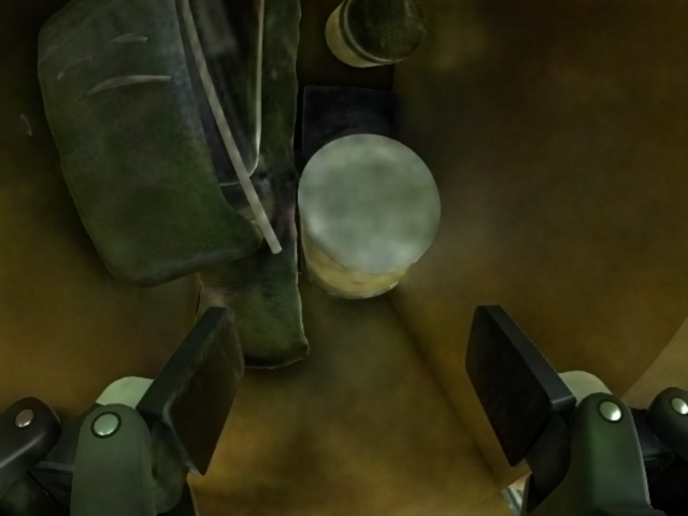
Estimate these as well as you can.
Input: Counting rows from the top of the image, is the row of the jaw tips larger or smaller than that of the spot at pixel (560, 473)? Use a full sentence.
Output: The row number is smaller for the jaw tips.
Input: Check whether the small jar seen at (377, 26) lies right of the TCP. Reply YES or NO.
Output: YES
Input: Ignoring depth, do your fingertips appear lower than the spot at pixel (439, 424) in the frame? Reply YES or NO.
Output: NO.
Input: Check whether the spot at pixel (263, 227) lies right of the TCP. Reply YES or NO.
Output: NO
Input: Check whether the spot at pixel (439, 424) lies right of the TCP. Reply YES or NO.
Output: YES
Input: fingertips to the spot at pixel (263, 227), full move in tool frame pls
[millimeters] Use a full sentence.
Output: Using the gripper's own axes, the move from the fingertips to the spot at pixel (263, 227) is 26 mm left, 27 mm up and 8 mm forward.
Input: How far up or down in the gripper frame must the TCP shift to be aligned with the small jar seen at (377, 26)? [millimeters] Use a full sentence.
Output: The gripper's vertical error to the small jar seen at (377, 26), expressed in its own frame, is 121 mm up.
